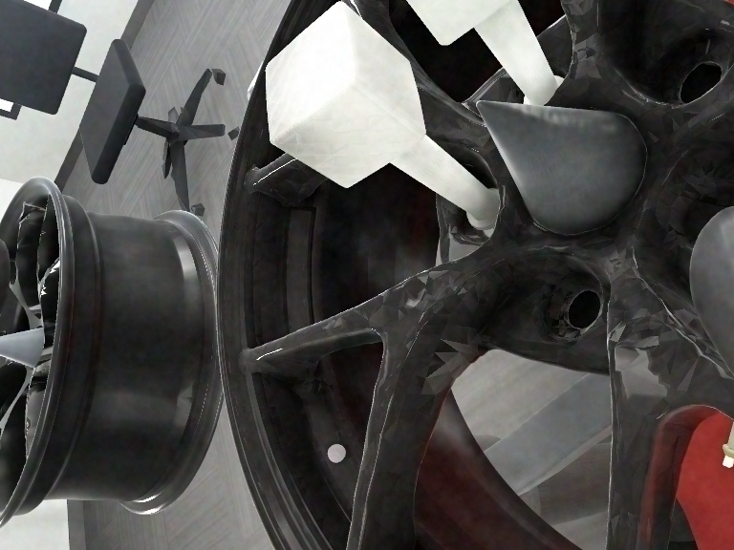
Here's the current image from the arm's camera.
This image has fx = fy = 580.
Of the white block-headed rod seen at 330,98 and pixel 519,505, the one farther from the camera is pixel 519,505.
Of pixel 407,536 and pixel 87,378, the one farther from the camera is pixel 87,378.
Of pixel 513,418 and pixel 539,264, the one farther from the camera is pixel 513,418.
Of pixel 570,445 and pixel 550,200, the one farther from the camera is pixel 570,445.
The 3D distance between pixel 407,536 and pixel 513,418 comes to 1151 mm.
The distance from the white block-headed rod seen at 330,98 to pixel 570,445 is 479 mm.
